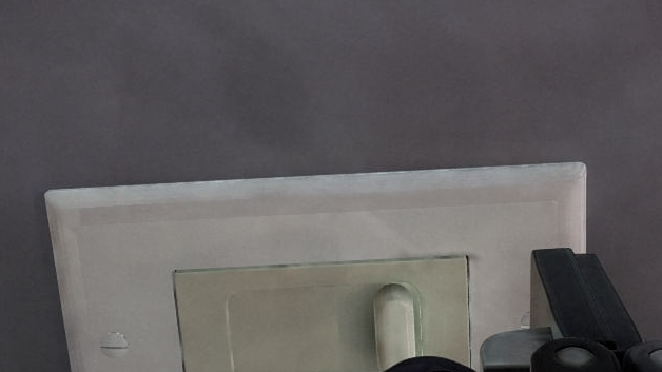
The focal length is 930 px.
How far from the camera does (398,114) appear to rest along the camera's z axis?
0.206 meters

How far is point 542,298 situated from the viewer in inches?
5.99

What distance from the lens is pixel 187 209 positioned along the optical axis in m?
0.208

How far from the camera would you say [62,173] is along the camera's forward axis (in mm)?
213

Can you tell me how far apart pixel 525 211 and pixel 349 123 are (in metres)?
0.044

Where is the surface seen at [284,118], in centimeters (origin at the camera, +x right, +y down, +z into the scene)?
(-1.0, -1.5, 20.8)

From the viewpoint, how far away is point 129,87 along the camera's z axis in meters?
0.207

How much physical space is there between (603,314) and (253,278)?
92mm

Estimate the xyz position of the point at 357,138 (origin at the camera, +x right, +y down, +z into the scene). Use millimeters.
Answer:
(6, -11, 208)

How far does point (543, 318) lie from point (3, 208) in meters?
0.127

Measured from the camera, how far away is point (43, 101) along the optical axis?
209 mm

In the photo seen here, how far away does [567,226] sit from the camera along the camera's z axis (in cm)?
20.6

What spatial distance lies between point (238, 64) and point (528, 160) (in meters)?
0.068

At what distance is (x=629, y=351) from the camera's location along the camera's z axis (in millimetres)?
124
